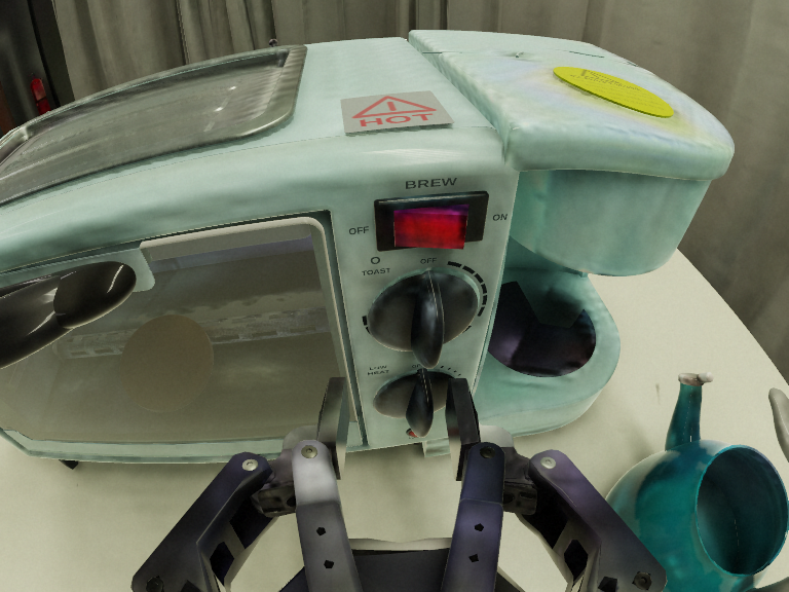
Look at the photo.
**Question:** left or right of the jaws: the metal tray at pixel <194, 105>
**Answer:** left

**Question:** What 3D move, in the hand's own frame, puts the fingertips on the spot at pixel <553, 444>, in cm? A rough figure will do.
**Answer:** right by 11, down by 9 and forward by 5

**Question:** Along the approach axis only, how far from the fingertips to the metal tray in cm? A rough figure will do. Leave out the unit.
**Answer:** 6

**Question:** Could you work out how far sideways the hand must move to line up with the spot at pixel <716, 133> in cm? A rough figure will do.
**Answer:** right by 13

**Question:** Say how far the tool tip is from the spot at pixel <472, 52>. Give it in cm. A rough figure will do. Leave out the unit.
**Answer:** 16

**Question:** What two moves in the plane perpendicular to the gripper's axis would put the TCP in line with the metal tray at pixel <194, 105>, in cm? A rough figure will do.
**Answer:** left by 10 and up by 12

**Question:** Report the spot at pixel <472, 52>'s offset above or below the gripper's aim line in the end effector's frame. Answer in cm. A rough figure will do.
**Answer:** up by 14

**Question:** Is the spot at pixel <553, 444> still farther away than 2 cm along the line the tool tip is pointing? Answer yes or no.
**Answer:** Yes.

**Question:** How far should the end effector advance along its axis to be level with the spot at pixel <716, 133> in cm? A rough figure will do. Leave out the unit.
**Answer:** 1

